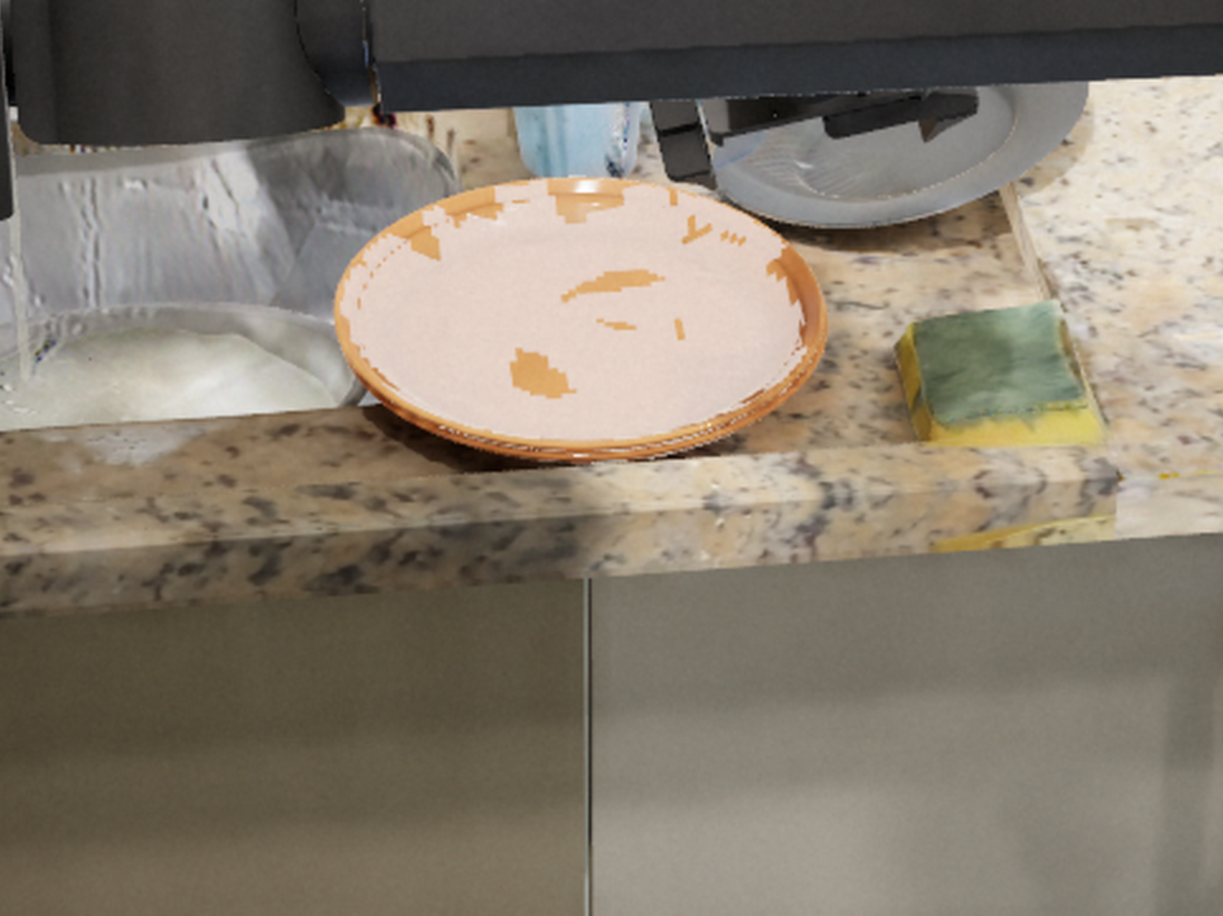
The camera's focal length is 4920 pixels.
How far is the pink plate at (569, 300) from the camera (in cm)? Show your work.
Actual size ≈ 24.8 cm
Opposite edges: (333, 314), (824, 314)
Apparent size = 824 - 333 = 491 px
Distance from the camera = focal length · actual size / apparent size = 4920 · 24.8 / 491 = 248.5 cm
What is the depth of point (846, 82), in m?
1.847
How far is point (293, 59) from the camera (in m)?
1.843
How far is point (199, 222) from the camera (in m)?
2.751
